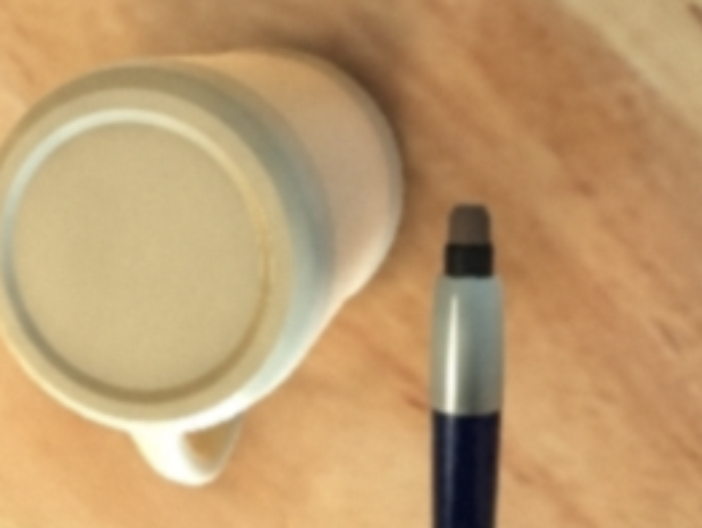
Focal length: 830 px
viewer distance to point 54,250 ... 146 millimeters
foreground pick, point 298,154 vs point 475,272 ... point 475,272
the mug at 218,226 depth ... 141 millimeters
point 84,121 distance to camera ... 139 millimeters
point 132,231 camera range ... 143 millimeters
